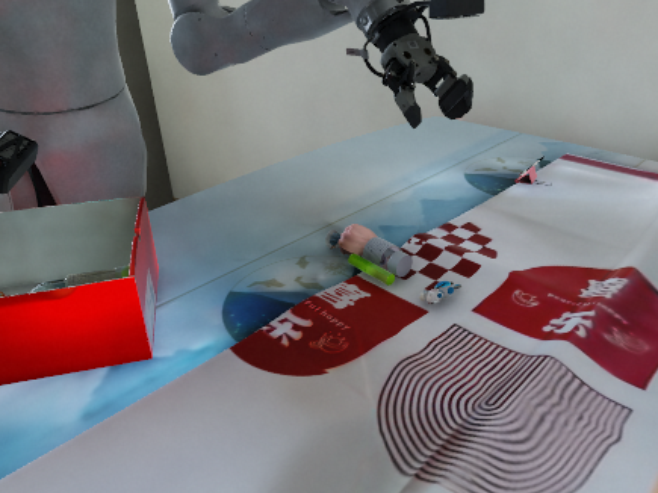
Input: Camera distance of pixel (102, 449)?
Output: Approximately 0.490 meters.
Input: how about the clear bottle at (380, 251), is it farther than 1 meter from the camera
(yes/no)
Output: No.
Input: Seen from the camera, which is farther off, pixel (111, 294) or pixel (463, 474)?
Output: Pixel (111, 294).
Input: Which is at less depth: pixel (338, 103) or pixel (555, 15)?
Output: Pixel (555, 15).
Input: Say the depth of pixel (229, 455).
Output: Approximately 0.478 meters.
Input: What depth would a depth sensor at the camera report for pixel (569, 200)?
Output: Approximately 0.939 meters.
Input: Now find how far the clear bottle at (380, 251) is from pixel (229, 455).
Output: Approximately 0.345 meters.
